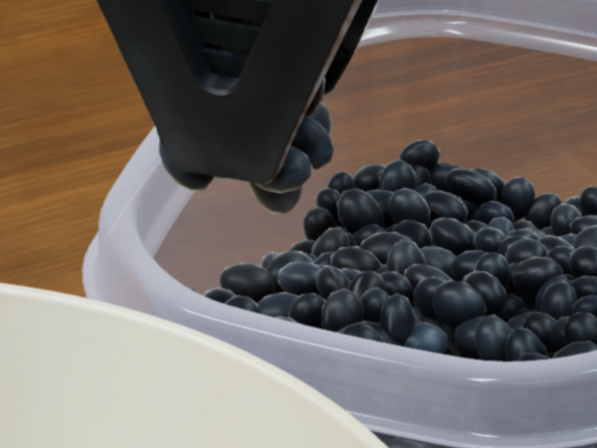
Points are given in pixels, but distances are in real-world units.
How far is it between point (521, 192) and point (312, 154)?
0.218 meters

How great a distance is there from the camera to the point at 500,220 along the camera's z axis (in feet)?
2.027

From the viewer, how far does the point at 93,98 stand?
753 mm

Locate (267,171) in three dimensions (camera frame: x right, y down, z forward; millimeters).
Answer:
(-4, -7, 421)

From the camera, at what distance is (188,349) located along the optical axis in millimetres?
457

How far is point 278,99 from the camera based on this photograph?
41.3 cm

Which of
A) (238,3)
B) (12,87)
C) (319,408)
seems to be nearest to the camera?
(238,3)

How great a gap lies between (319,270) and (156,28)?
17.5 cm

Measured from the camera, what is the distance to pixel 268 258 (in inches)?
23.97

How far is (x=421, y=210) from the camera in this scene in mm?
628

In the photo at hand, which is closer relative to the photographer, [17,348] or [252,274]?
[17,348]

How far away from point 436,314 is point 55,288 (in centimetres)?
12.4

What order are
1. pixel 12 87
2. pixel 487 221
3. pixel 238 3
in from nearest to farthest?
pixel 238 3
pixel 487 221
pixel 12 87

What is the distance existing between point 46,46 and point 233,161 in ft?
1.186

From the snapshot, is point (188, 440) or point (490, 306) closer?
point (188, 440)

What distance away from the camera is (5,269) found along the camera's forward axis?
2.225 ft

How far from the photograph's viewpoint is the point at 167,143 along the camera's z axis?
0.424 m

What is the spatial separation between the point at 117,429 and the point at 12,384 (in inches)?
0.71

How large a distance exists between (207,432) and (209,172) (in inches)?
2.03

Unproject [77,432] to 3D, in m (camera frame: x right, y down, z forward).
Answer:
(-0.034, 0.032, 0.470)

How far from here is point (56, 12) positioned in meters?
0.795

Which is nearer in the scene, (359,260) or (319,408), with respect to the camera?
(319,408)

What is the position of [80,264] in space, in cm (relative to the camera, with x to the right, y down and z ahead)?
(-4.9, 0.9, 68.2)
